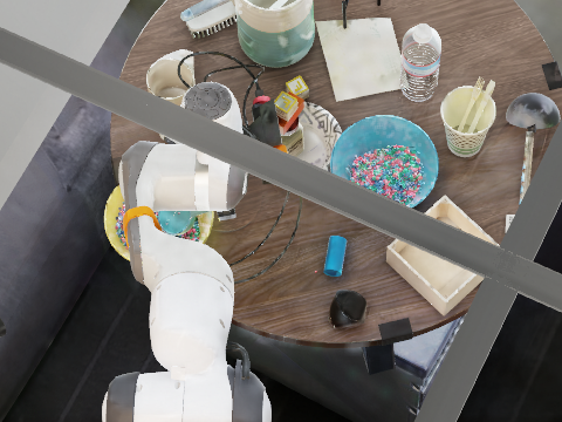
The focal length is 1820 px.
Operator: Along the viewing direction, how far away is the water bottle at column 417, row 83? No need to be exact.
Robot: 3.0 meters, roughly.
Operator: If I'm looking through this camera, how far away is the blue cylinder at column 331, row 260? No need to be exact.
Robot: Approximately 2.9 meters.
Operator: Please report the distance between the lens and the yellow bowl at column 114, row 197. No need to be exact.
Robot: The yellow bowl at column 114, row 197 sits about 2.9 meters away.
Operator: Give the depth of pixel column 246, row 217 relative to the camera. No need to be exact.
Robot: About 3.0 meters.
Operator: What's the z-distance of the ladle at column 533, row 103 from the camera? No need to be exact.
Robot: Close to 3.0 meters.
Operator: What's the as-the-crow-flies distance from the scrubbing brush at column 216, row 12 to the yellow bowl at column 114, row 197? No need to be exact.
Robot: Estimated: 0.4 meters.
